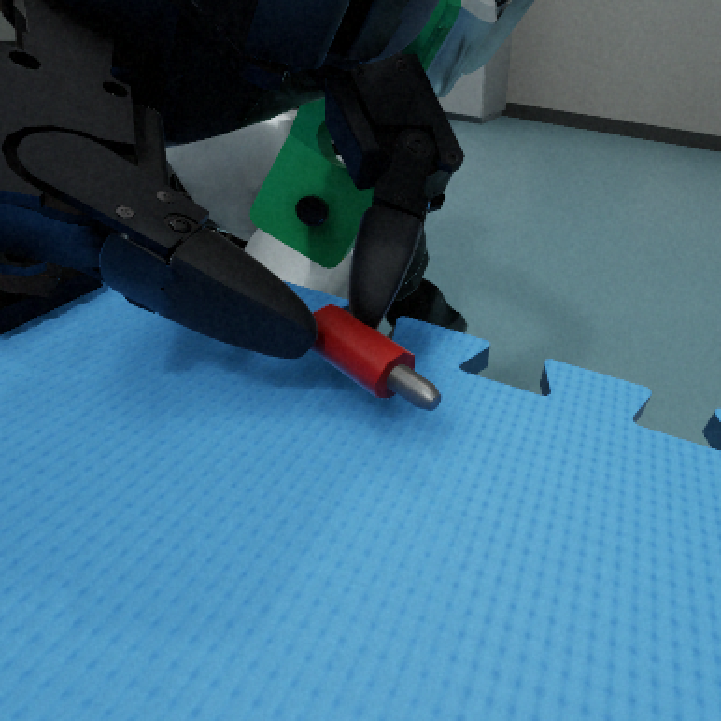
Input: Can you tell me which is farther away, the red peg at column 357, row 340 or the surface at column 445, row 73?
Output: The surface at column 445, row 73.
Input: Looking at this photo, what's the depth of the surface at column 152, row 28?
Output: Around 4.3 inches.
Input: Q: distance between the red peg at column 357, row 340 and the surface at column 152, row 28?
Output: Around 3.2 inches.
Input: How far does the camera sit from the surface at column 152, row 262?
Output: Around 4.0 inches.
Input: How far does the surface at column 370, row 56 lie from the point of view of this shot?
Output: Around 3.7 inches.
